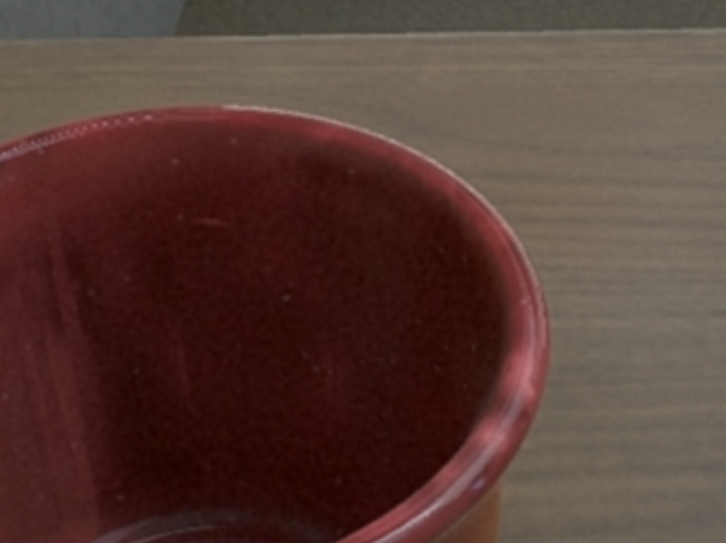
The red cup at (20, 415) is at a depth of 0.20 m.
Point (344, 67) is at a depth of 0.35 m.
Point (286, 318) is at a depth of 0.20 m.
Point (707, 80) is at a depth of 0.34 m.
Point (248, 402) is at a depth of 0.21 m.
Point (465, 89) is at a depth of 0.34 m.
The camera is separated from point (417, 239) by 0.17 m.
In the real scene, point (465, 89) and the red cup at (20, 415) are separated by 0.18 m, point to point.
